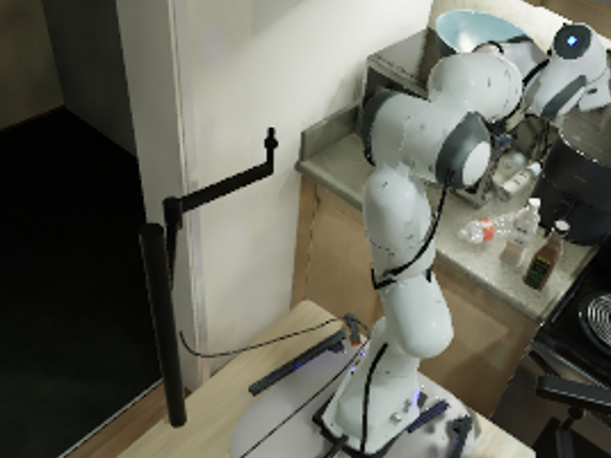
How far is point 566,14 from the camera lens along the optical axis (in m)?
1.539

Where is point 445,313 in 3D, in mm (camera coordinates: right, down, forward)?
(251, 150, 1116)

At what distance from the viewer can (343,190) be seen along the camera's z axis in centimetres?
192.3

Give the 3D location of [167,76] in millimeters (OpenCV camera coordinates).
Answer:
(-276, -319, 1500)

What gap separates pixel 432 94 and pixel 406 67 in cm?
94.9

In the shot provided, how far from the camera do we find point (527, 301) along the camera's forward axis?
1651 millimetres

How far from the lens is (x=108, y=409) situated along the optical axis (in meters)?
2.334

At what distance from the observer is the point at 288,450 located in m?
1.355

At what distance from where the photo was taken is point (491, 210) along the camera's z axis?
1.909 meters

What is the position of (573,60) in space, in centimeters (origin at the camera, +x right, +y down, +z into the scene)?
(48.7, -30.5, 113.5)

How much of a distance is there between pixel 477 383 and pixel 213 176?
1014mm

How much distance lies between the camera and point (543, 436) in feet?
5.520

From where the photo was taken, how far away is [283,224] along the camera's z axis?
7.034 ft

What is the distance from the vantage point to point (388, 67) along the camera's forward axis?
189.4cm
